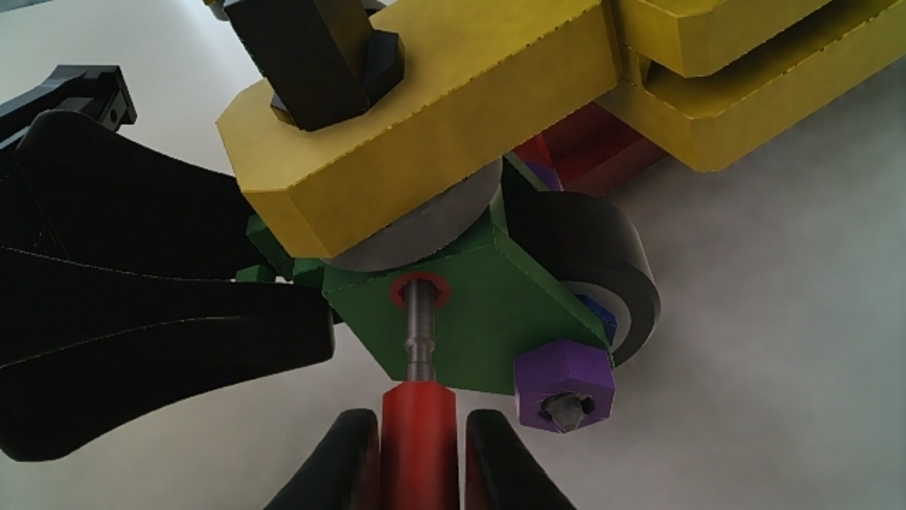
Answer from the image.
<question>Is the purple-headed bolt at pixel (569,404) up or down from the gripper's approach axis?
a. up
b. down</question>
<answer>b</answer>
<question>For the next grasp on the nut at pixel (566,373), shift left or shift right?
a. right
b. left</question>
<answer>a</answer>
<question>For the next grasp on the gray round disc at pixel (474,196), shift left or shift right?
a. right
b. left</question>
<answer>a</answer>
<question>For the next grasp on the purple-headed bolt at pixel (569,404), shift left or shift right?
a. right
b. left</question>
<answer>a</answer>
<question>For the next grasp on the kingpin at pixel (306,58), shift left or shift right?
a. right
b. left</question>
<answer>b</answer>
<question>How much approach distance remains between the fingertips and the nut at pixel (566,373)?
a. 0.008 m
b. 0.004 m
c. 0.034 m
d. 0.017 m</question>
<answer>c</answer>
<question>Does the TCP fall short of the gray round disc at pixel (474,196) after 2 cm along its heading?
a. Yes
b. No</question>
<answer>a</answer>
